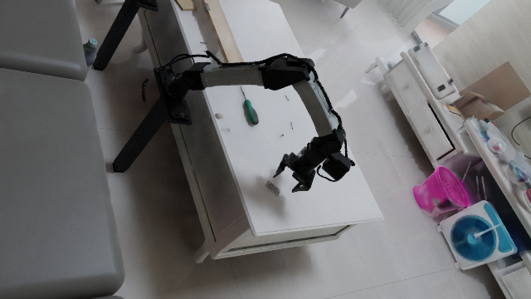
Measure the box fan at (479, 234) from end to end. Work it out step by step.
Actual span: about 34.8 cm
Opposite edges: (451, 249), (503, 223)
Span in the image = sqrt((503 - 451)^2 + (249 - 223)^2) = 58 px
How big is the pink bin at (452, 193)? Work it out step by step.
Actual span: about 24.8 cm
Opposite edges: (426, 178), (452, 210)
Span in the image = sqrt((452 - 426)^2 + (210 - 178)^2) = 41 px
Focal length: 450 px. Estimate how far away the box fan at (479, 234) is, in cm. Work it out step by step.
Distance = focal length * actual span / span in the image = 450 * 34.8 / 58 = 270.0 cm
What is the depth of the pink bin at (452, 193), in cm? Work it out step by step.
Distance = focal length * actual span / span in the image = 450 * 24.8 / 41 = 272.2 cm
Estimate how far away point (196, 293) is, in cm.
161.0
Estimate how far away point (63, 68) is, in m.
1.29
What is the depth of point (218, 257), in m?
1.51
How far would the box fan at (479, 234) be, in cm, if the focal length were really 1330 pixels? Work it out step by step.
Distance = focal length * actual span / span in the image = 1330 * 34.8 / 58 = 798.0 cm
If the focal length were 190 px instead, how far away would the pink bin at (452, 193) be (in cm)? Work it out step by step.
Distance = focal length * actual span / span in the image = 190 * 24.8 / 41 = 114.9 cm
